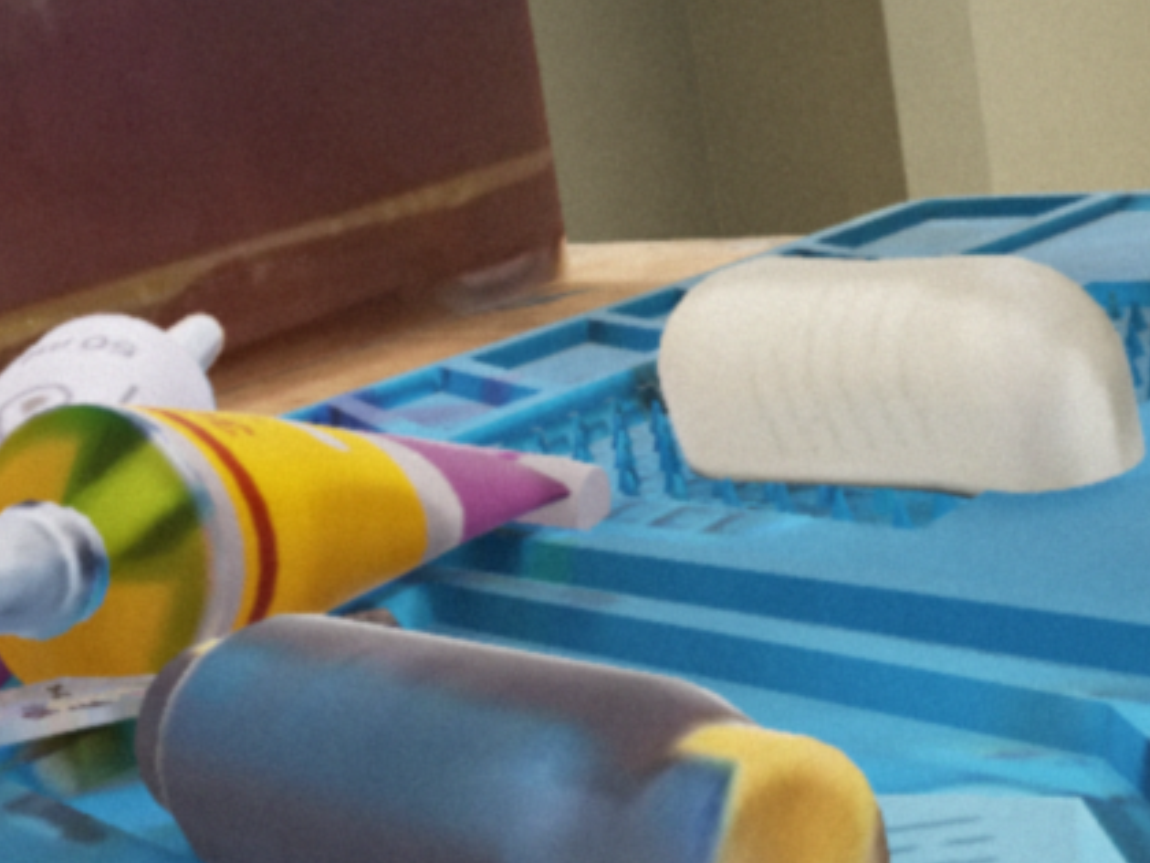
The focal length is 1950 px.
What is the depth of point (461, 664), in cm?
12.6
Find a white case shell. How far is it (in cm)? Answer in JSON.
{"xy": [978, 352], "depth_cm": 20.0}
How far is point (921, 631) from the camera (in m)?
0.170
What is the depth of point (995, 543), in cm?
18.8
